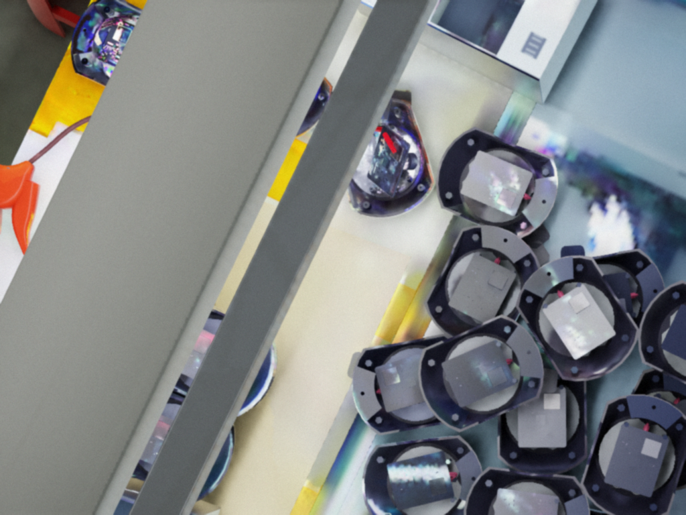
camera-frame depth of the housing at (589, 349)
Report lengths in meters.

1.62 m.

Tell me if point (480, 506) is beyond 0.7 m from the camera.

Yes.

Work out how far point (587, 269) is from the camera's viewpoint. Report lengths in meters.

1.65 m.

